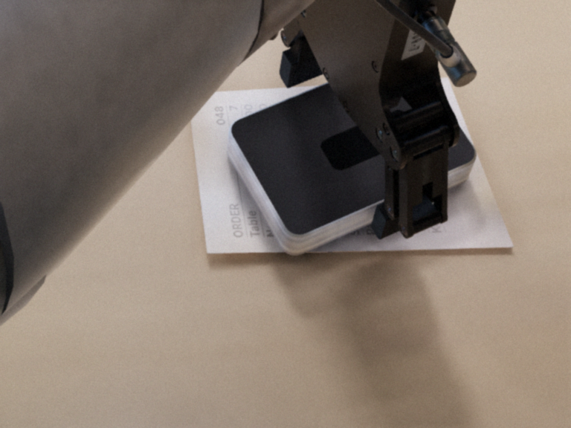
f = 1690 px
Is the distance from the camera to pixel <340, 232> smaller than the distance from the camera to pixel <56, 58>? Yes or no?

No.

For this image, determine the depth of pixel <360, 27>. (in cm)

~59.4 centimeters.

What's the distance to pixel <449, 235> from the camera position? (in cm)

~69.0 centimeters.

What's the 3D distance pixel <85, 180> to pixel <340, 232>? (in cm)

~38.2 centimeters.

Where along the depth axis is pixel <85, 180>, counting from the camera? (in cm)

~30.0 centimeters.

